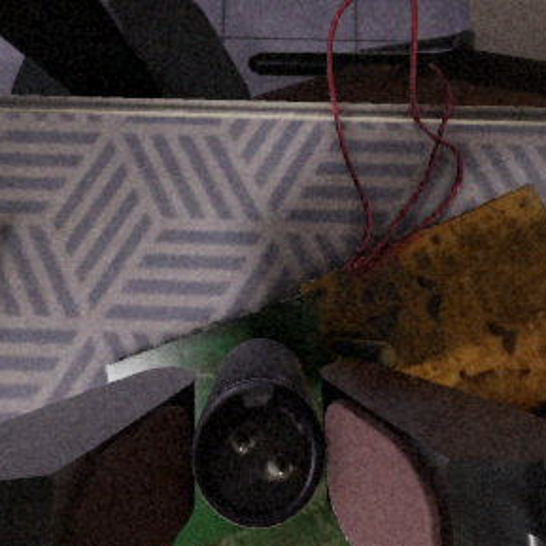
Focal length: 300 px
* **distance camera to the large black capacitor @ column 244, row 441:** 0.084 metres
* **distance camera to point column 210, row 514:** 0.147 metres
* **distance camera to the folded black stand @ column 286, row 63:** 0.353 metres
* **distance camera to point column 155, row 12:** 0.615 metres
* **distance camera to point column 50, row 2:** 0.313 metres
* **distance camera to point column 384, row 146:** 0.137 metres
